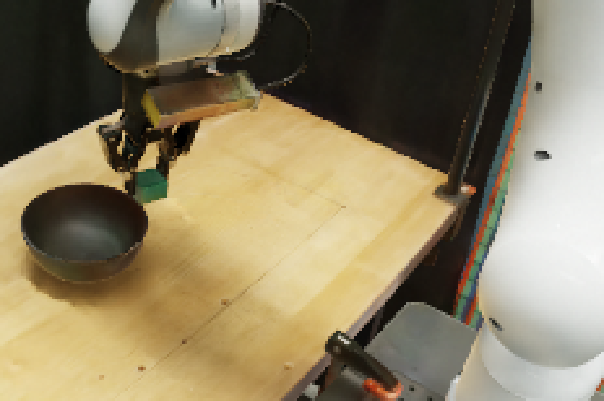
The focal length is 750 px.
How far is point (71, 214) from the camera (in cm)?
101.3
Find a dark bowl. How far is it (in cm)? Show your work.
Pixel: (97, 230)
Edges: (21, 233), (145, 233)
Size in pixels = 145 − 21 = 124 px
Physical size ≈ 16.6 cm
Depth = focal length × physical size ÷ size in pixels = 750 × 16.6 ÷ 124 = 100.4 cm
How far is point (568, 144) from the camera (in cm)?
42.8
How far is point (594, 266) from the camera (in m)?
0.40
